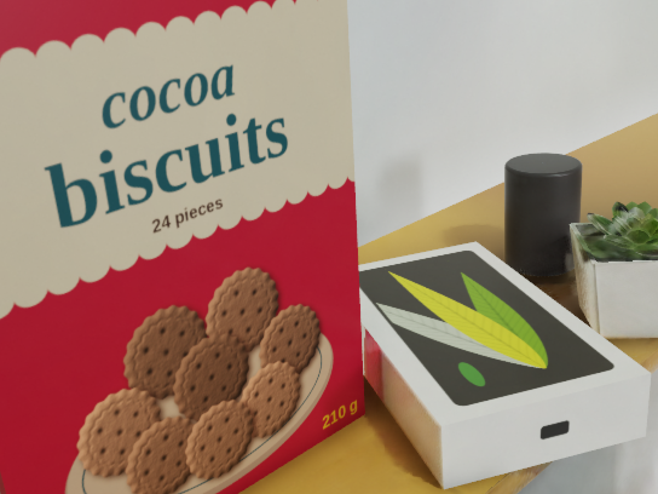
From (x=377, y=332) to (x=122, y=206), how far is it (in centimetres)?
14.9

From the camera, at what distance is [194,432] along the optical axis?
11.38 inches

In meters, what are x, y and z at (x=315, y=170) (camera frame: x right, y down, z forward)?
(-0.005, -0.027, 0.298)

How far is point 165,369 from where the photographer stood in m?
0.27

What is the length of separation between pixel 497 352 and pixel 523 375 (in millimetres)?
20

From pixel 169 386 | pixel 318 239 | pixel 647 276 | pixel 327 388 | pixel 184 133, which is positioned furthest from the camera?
pixel 647 276

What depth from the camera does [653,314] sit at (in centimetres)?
38.9

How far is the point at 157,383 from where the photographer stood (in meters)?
0.27

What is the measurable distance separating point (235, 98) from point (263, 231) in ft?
0.16

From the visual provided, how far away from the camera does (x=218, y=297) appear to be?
281 millimetres

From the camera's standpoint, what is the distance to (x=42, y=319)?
238mm

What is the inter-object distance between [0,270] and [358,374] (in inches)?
6.40

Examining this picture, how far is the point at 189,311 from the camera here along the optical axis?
0.27 m

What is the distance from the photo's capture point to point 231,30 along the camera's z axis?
0.848 ft

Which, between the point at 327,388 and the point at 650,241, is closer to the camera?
the point at 327,388

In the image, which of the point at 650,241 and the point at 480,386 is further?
the point at 650,241

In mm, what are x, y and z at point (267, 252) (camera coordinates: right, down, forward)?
(-21, 2, 292)
